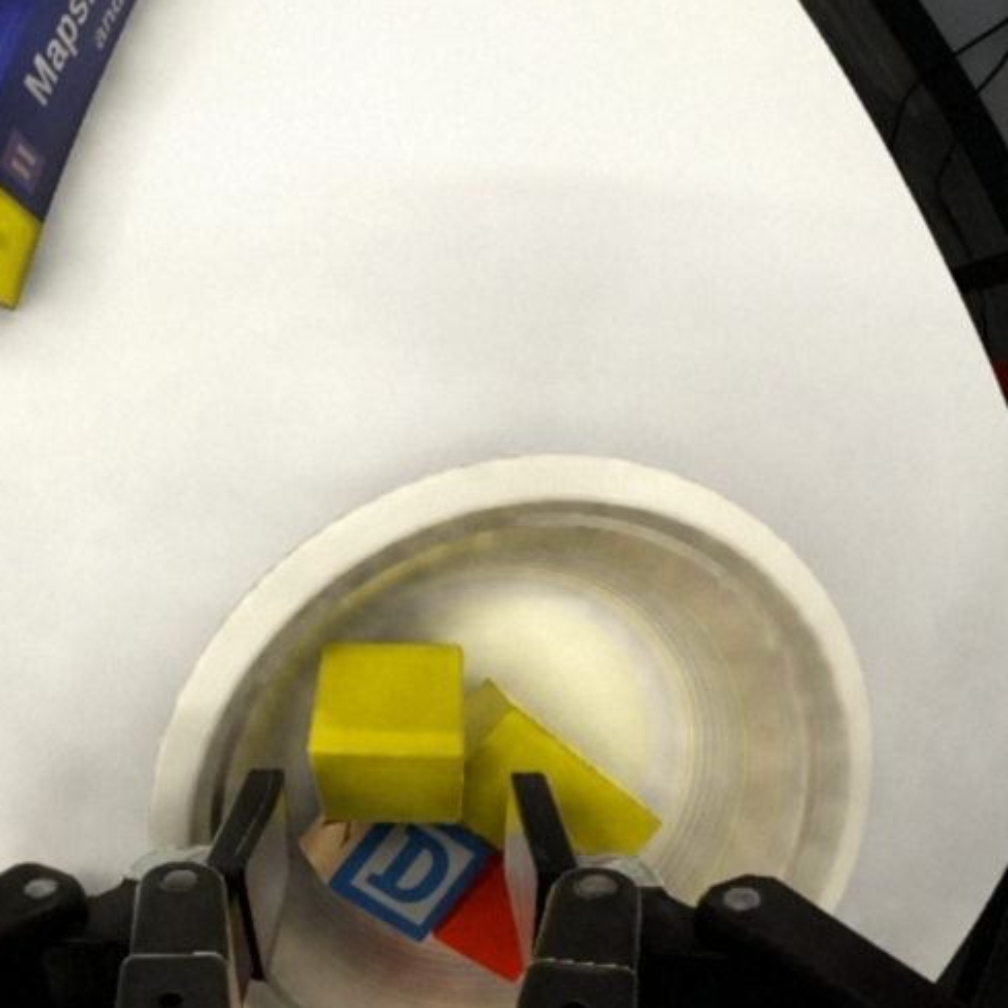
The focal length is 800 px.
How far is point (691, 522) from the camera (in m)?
0.15
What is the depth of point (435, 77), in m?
0.20
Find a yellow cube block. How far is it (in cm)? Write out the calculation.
Pixel: (372, 771)
Endpoints: (309, 731), (463, 731)
Size in the image = 463 - 309 = 154 px
Actual size ≈ 2.8 cm
Distance from the camera = focal length * actual size / size in the image = 800 * 2.8 / 154 = 14.5 cm
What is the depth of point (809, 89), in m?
0.22
